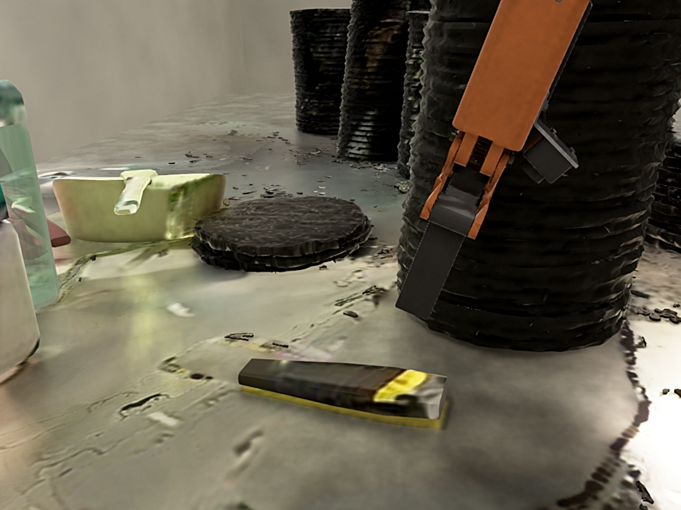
<question>Work out whether the box cutter near column 431, row 395 or the green dustpan near column 132, row 211 is the more distant one.</question>
<answer>The green dustpan.</answer>
<question>Please estimate how far the large dark disc near column 268, row 261 lies from the green dustpan near column 132, row 211.</question>
<answer>0.151 m.</answer>
<question>How far away from the viewer does the large dark disc near column 268, row 261 sit?</question>
<answer>0.683 m.</answer>
